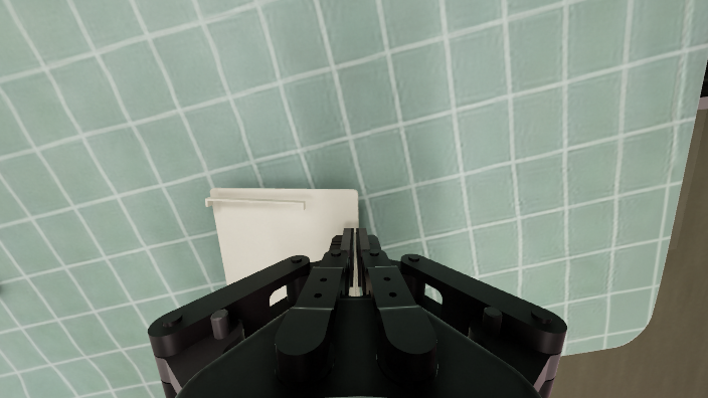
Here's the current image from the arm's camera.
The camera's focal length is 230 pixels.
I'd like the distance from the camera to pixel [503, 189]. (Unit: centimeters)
18.4cm.
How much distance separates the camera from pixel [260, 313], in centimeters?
Roughly 8.7cm from the viewpoint.
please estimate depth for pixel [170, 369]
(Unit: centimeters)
Pixel [170, 369] sits about 6.2cm away.
